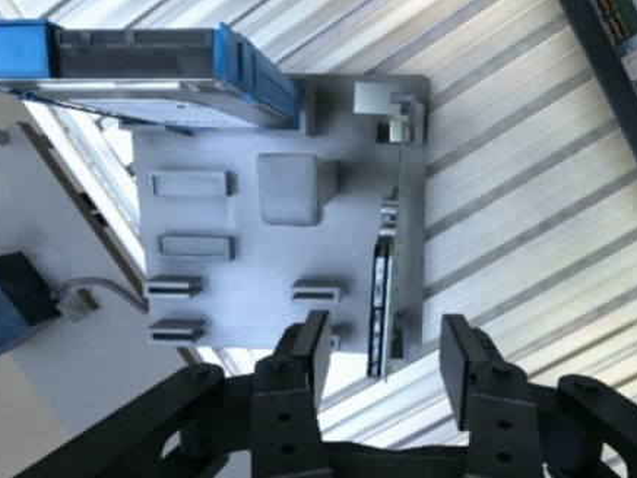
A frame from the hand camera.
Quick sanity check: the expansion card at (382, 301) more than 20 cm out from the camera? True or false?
True.
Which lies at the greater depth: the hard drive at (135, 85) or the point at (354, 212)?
Probably the point at (354, 212).
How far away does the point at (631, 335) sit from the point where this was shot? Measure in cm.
30.8 cm from the camera.
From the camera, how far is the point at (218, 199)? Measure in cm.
About 34.0 cm.
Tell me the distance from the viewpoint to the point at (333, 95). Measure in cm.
That's 31.5 cm.
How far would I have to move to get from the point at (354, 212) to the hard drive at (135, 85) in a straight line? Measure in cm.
Roughly 18.0 cm in a straight line.
